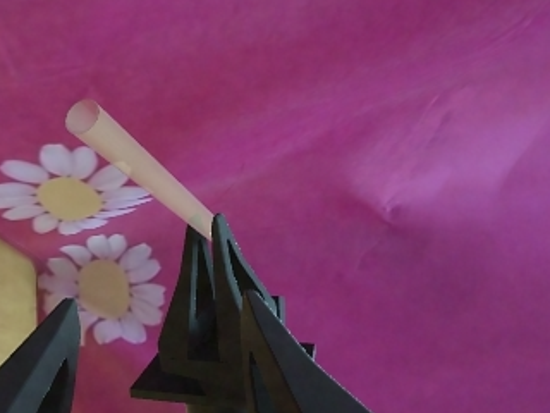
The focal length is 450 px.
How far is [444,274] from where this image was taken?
2.173 ft

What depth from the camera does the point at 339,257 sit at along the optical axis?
650mm

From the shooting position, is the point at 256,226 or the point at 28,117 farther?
the point at 256,226

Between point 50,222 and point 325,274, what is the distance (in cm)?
36.8

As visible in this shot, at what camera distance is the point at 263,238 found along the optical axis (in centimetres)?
63.6

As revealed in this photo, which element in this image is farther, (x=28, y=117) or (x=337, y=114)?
(x=337, y=114)

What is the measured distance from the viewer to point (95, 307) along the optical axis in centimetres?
59.9

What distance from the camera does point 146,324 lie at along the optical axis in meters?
0.596

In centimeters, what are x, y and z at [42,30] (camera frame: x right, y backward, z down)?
(-14.4, -25.1, -11.0)

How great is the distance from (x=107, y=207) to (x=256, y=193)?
0.187 metres

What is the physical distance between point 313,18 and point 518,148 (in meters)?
0.394

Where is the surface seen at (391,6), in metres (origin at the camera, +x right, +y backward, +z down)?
(0.076, -0.335, -0.140)

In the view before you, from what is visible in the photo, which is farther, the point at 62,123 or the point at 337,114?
the point at 337,114

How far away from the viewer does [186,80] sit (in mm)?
343

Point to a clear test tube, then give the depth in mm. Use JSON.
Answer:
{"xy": [153, 179], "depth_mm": 184}

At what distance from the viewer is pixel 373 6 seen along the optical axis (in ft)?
1.087

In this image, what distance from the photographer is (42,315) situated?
60.6 cm

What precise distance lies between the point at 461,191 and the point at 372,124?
0.768 feet
